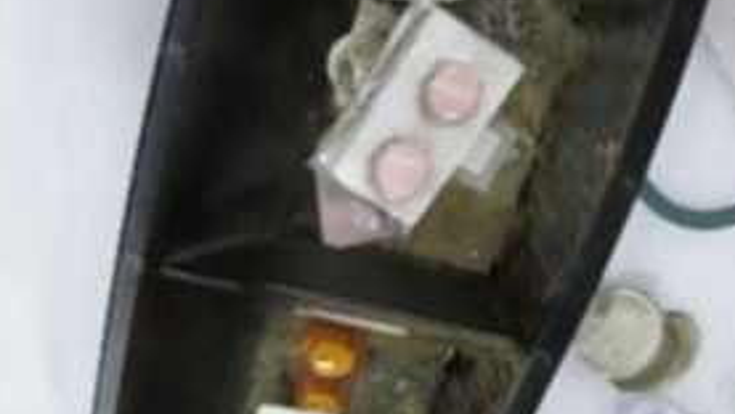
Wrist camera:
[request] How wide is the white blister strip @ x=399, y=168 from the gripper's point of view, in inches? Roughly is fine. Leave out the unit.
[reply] 1
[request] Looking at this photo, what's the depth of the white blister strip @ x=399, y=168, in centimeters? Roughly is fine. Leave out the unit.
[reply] 13
